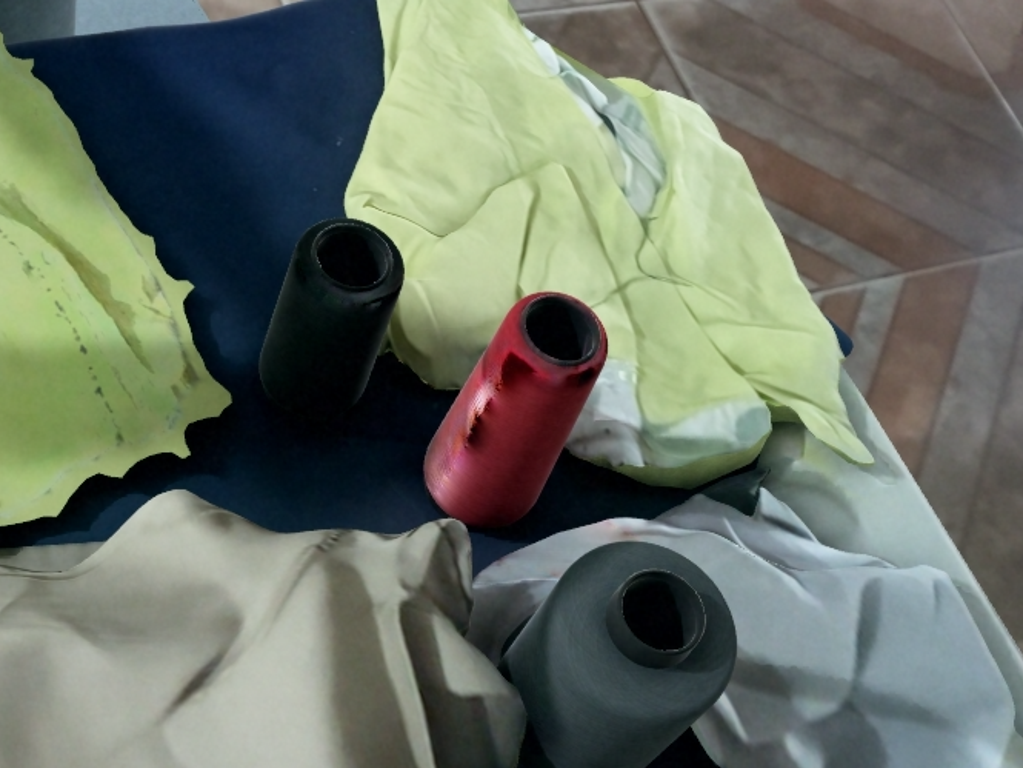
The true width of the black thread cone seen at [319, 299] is 0.05 m.
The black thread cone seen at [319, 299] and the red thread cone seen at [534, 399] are 0.10 m apart.
